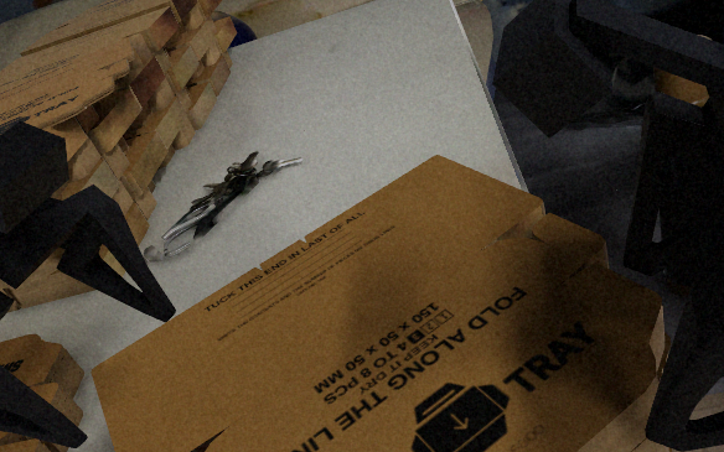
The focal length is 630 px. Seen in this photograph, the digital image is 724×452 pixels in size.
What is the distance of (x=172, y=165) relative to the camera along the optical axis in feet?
2.639

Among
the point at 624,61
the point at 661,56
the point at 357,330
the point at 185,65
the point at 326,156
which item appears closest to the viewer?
the point at 661,56

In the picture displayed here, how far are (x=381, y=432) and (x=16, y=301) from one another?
0.501 meters

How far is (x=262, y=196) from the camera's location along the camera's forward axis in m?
0.656

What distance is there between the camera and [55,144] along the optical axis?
277 mm

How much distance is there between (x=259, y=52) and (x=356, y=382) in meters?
0.913

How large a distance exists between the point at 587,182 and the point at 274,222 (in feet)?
4.458

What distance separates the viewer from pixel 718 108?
0.649ft

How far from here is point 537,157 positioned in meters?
1.935

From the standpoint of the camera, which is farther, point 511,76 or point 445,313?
point 445,313

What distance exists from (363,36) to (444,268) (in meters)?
0.729

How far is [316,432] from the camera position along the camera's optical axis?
0.268 m

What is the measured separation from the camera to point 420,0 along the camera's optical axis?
104.1 centimetres

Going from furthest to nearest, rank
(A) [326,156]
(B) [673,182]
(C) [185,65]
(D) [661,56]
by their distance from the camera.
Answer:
(B) [673,182], (C) [185,65], (A) [326,156], (D) [661,56]

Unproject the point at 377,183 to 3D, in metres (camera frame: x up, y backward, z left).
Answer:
(0.040, -0.600, -0.015)

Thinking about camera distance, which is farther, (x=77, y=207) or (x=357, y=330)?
(x=77, y=207)

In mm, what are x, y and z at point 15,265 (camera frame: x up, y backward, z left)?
(-20, -314, 172)

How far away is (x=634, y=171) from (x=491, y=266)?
1.575 m

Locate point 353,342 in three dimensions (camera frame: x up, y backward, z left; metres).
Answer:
(-0.057, -0.305, 0.004)

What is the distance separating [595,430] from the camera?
227 mm

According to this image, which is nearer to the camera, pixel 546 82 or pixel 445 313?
pixel 546 82

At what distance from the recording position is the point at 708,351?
162mm

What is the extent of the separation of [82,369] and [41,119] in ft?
0.755
